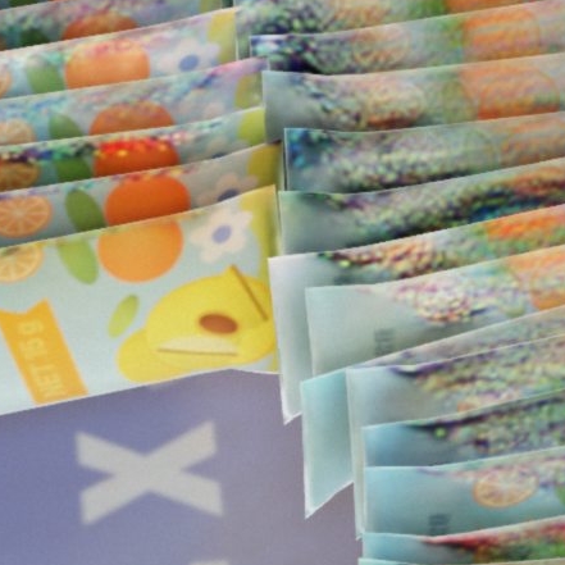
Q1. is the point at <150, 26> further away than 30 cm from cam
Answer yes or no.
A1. Yes

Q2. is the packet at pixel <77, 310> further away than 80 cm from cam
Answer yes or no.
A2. No

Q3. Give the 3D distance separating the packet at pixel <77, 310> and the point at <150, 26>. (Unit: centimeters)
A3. 6.5 cm

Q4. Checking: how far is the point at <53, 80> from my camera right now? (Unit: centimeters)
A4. 47.8 cm

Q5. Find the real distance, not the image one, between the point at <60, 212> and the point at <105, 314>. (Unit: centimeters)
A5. 2.4 cm

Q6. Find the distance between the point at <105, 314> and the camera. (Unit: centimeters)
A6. 47.2 cm

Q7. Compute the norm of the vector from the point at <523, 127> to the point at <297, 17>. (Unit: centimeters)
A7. 5.6 cm

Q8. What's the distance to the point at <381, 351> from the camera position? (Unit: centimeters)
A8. 46.0 cm

